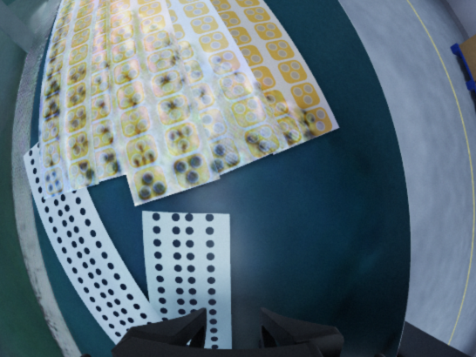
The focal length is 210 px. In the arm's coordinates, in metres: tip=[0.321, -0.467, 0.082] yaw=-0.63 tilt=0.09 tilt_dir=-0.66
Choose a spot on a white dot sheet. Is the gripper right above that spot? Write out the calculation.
White dot sheet: at (118, 291)
Going straight down, the gripper lands at: (227, 284)
Gap right in the picture ≈ -0.108 m
Gap up in the picture ≈ -0.016 m
Picture right, in the arm's axes = (cos(yaw), sin(yaw)) = (cos(-0.63), sin(-0.63)) = (0.808, -0.589)
Picture up, in the arm's axes = (-sin(yaw), cos(yaw)) = (0.589, 0.808)
Move = gap right × picture right + gap up × picture up = -0.108 × (0.808, -0.589) + (-0.016) × (0.589, 0.808) = (-0.097, 0.051) m
New position = tip + move = (0.321, -0.467) + (-0.097, 0.051) = (0.224, -0.416) m
Distance to move = √((-0.097)² + 0.051²) = 0.110 m
Lined up (within 0.02 m)? 0.110 ≥ 0.02, so no
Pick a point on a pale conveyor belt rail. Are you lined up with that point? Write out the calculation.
Pale conveyor belt rail: at (22, 133)
Going straight down, the gripper lands at: (227, 284)
Gap right in the picture ≈ -0.261 m
Gap up in the picture ≈ 0.148 m
Picture right, in the arm's axes = (cos(yaw), sin(yaw)) = (cos(-0.63), sin(-0.63)) = (0.808, -0.589)
Picture up, in the arm's axes = (-sin(yaw), cos(yaw)) = (0.589, 0.808)
Move = gap right × picture right + gap up × picture up = -0.261 × (0.808, -0.589) + 0.148 × (0.589, 0.808) = (-0.124, 0.273) m
New position = tip + move = (0.321, -0.467) + (-0.124, 0.273) = (0.197, -0.194) m
Distance to move = √((-0.124)² + 0.273²) = 0.300 m
Lined up (within 0.02 m)? 0.300 ≥ 0.02, so no
